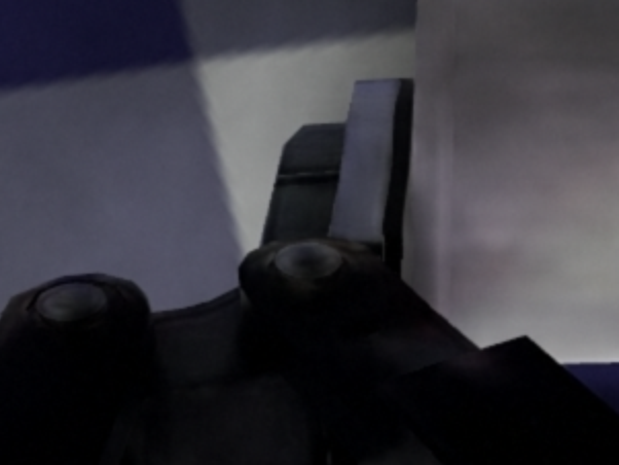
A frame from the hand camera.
Input: Tell me: the spot at (321, 346) or the white container near (593, 138), which is nearer the camera?
Output: The spot at (321, 346), I think.
Input: Tell me: the spot at (523, 350) or the spot at (478, 17), which is nearer the camera?
Output: The spot at (523, 350), I think.
Input: please estimate depth for the spot at (469, 208)
Output: Roughly 135 millimeters from the viewpoint.
Input: How far back from the lens is the spot at (488, 266)?
Output: About 137 millimeters from the camera.
Input: What depth would a depth sensor at the camera report for the spot at (342, 252)?
Output: Approximately 121 millimeters.
Input: Could you work out the distance between the white container near (593, 138) and the spot at (478, 17)?
Output: Somewhere around 17 millimeters.
Input: How far is the spot at (342, 252) from the spot at (469, 208)?
Output: Around 19 millimeters, point to point.
Input: Work out how far the spot at (455, 282) is from the camera's viewpoint.
Output: 138 millimeters from the camera.
